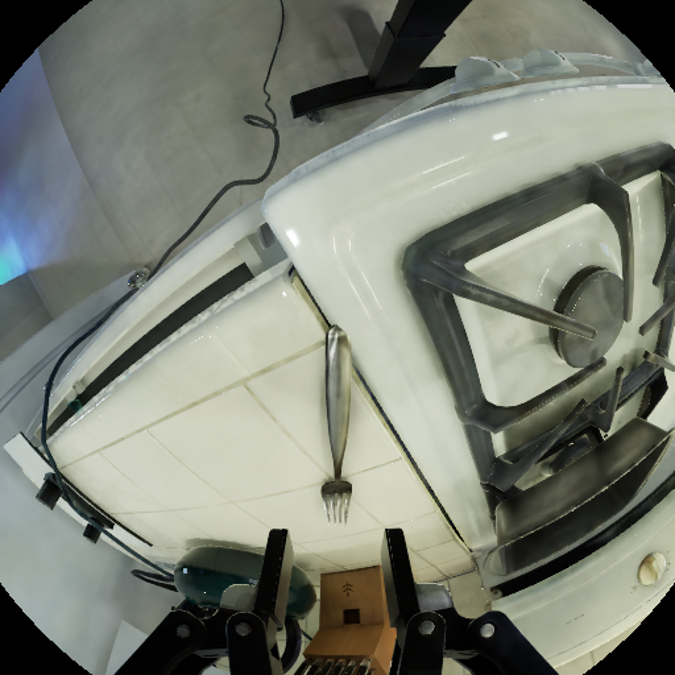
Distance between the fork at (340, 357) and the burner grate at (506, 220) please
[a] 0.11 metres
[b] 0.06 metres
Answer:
a
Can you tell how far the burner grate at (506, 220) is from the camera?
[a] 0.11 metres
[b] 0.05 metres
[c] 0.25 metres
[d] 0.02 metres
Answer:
a
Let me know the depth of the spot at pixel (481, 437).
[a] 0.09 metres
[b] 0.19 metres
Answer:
b
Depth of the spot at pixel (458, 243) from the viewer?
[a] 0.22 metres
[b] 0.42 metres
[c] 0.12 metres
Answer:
c
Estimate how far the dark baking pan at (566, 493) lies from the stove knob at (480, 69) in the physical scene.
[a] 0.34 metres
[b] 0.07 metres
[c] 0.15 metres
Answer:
a
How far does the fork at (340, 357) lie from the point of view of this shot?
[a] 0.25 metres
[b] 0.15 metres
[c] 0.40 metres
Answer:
b
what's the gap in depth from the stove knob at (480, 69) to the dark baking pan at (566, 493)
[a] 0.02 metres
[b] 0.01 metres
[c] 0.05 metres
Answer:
c
